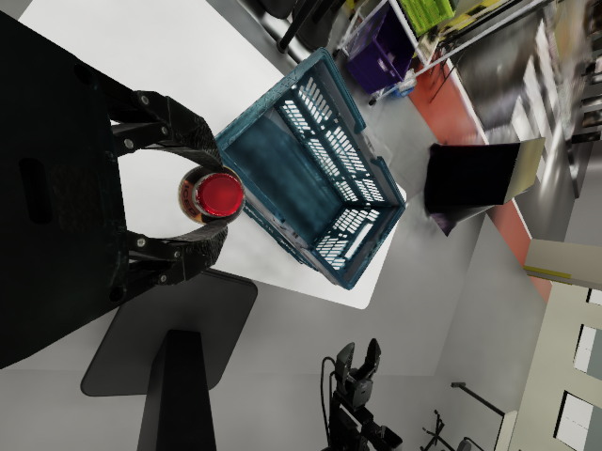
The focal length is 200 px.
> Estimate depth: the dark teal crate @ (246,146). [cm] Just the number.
56
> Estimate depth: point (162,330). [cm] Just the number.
91
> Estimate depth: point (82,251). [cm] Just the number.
6
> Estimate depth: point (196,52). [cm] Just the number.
48
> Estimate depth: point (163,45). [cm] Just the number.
44
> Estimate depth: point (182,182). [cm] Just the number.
19
